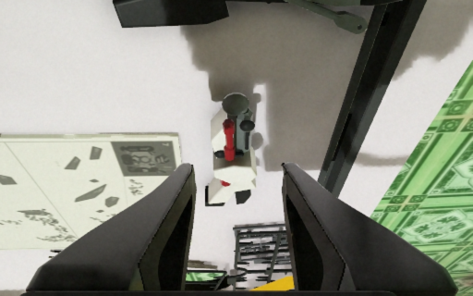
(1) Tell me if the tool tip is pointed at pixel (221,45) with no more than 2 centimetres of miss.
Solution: No
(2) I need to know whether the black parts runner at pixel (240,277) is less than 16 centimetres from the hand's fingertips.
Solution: No
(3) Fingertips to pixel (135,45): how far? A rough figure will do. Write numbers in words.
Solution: Seven centimetres
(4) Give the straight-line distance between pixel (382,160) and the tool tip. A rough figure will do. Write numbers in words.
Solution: Eleven centimetres
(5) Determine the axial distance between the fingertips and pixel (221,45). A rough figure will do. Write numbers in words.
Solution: Three centimetres
